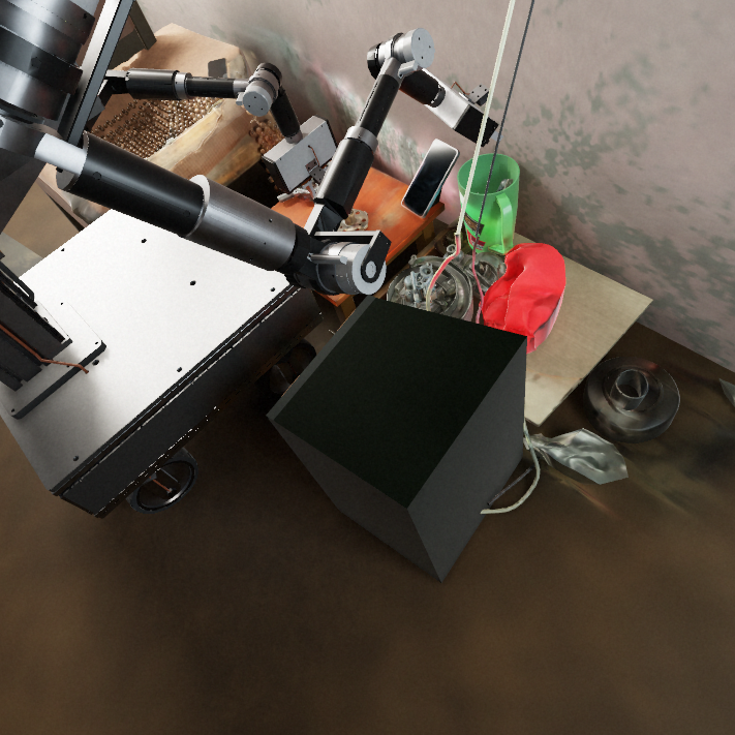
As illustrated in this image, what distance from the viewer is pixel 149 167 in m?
0.53

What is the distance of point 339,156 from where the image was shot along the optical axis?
77.7 centimetres

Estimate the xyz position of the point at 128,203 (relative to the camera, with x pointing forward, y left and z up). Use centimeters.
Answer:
(52.0, 21.8, 15.0)

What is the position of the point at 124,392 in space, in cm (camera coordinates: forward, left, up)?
(94.0, 40.1, -4.1)

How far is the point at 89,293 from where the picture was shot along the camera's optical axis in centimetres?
109.2

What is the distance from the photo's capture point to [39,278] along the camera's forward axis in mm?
1147

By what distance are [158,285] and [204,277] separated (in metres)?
0.09

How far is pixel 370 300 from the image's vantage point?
0.89 meters

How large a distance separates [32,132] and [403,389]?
512mm

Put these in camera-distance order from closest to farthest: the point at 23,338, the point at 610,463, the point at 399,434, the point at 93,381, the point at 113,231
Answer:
the point at 399,434 < the point at 23,338 < the point at 93,381 < the point at 610,463 < the point at 113,231

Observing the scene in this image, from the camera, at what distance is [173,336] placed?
0.98 metres

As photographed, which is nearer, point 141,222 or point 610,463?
point 610,463

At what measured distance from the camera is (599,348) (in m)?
1.11

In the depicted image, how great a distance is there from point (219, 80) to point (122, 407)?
0.62 meters

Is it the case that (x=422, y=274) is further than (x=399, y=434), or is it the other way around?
(x=422, y=274)

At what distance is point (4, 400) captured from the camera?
967 millimetres

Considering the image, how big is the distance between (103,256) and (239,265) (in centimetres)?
31.1
